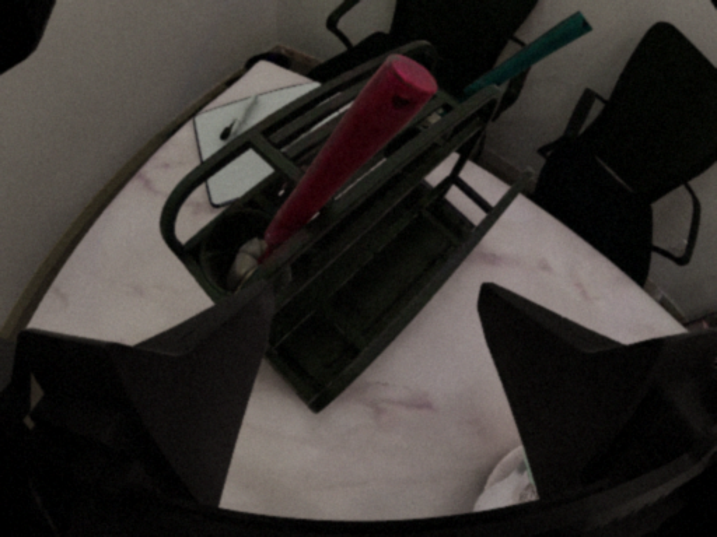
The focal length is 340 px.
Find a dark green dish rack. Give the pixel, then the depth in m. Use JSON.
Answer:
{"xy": [318, 322], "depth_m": 0.425}

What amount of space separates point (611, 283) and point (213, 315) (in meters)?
0.681

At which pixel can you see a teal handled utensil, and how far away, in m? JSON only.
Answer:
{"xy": [516, 65], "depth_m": 0.266}

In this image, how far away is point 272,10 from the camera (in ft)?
4.430

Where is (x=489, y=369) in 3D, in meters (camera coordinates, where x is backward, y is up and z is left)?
(-0.436, -0.144, -0.185)

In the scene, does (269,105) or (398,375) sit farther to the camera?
(269,105)

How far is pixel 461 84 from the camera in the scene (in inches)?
40.78

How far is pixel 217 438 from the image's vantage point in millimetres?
70

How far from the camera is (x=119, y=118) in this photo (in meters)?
1.032

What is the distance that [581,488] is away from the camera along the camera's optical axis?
4.1 cm

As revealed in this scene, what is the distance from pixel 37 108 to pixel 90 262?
86.5 cm

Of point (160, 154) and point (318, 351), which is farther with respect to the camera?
point (160, 154)

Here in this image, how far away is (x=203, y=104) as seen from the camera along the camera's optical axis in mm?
1423

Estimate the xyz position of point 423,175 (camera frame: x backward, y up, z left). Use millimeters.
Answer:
(-301, 87, -61)

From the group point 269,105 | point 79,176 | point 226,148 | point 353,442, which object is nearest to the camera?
point 226,148

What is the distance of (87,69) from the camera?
2.480 feet

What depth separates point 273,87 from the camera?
0.581 metres

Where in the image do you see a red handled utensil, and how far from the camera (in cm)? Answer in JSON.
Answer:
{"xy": [395, 80], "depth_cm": 10.6}

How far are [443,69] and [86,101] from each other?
52.44 inches

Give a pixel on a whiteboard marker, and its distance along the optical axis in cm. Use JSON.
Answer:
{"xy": [233, 125], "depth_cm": 50.9}

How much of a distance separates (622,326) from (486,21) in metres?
0.958
